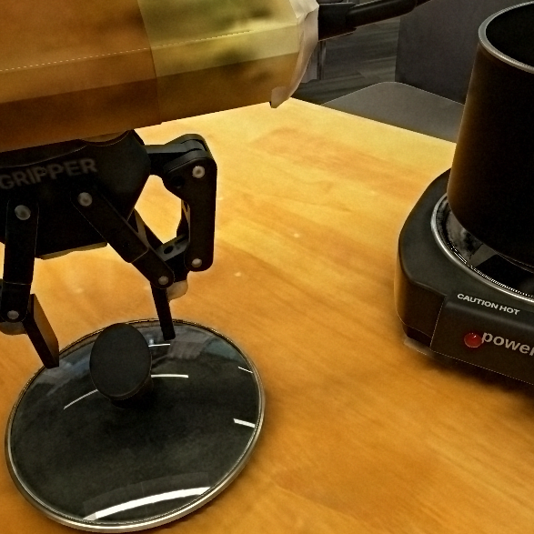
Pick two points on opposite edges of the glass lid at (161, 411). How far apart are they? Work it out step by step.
Actual size: about 16.5 cm
Endpoints: (15, 485), (255, 365)
Size in the image = sqrt((255 - 15)^2 + (485 - 365)^2) = 268 px
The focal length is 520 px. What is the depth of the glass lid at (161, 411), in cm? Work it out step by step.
Distance = focal length * actual size / size in the image = 520 * 16.5 / 268 = 32.0 cm
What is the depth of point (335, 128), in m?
0.637
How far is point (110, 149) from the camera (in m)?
0.208
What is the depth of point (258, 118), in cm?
67.4
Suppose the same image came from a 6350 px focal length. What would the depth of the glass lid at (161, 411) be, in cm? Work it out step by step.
Distance = focal length * actual size / size in the image = 6350 * 16.5 / 268 = 391.0 cm
